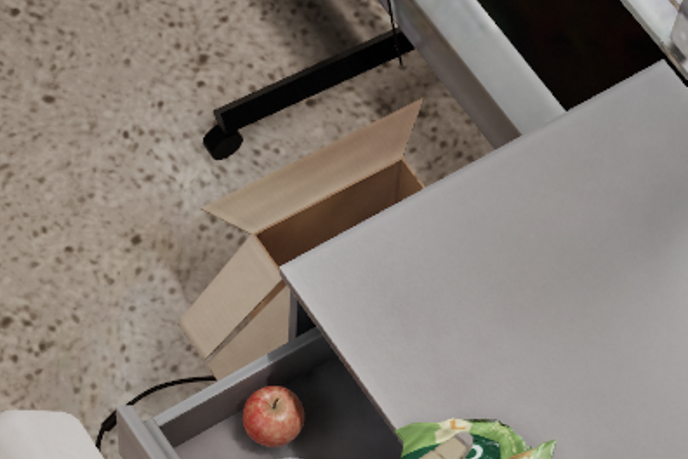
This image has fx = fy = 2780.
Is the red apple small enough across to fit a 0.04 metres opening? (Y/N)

N

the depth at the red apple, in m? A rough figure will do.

3.6 metres

